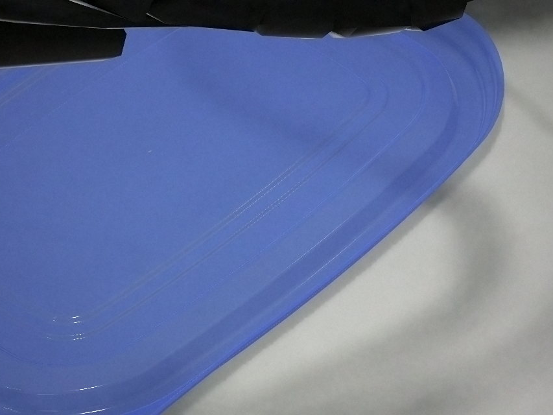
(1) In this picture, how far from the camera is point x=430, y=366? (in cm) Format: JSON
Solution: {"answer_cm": 45.9}
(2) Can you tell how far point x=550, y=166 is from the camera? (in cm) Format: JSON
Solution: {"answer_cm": 50.0}
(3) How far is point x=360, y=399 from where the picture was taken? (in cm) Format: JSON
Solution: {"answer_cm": 45.4}
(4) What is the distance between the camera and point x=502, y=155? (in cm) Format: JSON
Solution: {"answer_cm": 50.4}
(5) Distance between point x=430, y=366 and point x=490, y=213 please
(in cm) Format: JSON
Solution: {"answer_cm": 4.7}
